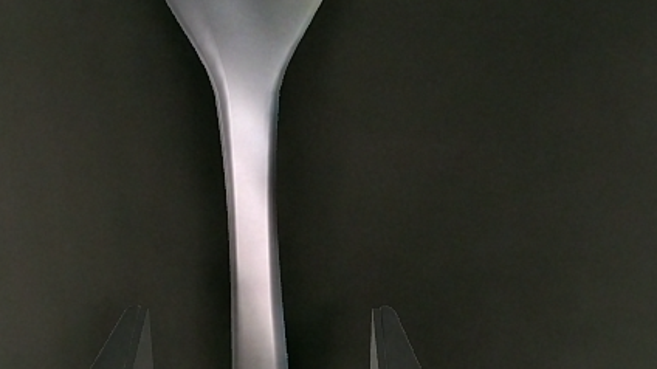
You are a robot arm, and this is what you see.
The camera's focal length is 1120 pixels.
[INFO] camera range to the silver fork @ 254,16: 13.4 cm
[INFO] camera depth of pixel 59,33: 14.0 cm
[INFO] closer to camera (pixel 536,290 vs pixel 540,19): pixel 540,19
